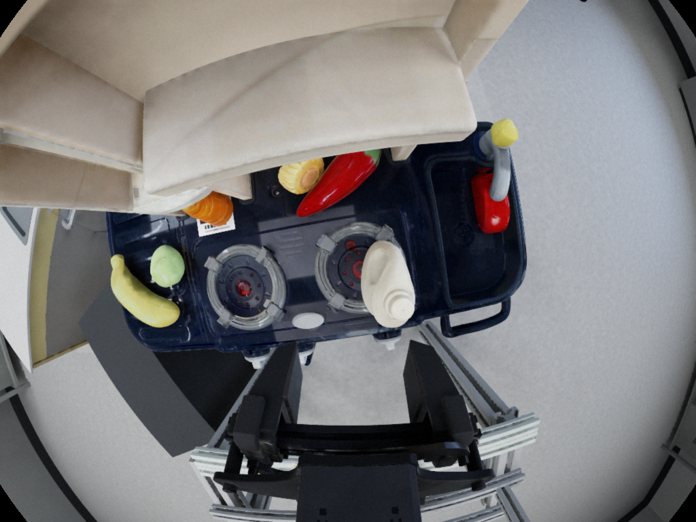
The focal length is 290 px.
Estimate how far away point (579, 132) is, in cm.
73.9
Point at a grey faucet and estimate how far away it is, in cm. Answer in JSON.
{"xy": [506, 135], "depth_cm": 18.7}
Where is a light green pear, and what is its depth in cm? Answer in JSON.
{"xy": [166, 262], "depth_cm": 22.0}
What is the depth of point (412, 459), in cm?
5.7
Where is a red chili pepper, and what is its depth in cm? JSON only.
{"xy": [349, 175], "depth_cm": 21.7}
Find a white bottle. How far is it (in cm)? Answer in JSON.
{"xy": [386, 293], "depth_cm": 16.1}
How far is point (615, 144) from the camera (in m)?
0.74
